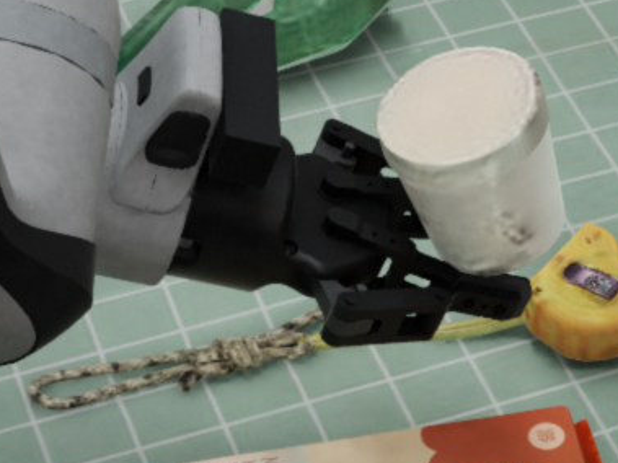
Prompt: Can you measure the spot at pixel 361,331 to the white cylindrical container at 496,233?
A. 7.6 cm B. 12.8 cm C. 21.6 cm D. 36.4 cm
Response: A.

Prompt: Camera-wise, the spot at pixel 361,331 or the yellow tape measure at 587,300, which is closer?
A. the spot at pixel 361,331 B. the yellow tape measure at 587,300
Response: A.

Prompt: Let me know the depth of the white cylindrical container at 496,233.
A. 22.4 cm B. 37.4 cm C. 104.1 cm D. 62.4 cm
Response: C.

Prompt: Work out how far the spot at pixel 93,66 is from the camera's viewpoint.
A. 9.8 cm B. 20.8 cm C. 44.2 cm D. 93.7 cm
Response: D.

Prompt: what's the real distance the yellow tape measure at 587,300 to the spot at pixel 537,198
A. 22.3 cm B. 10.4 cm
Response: A.

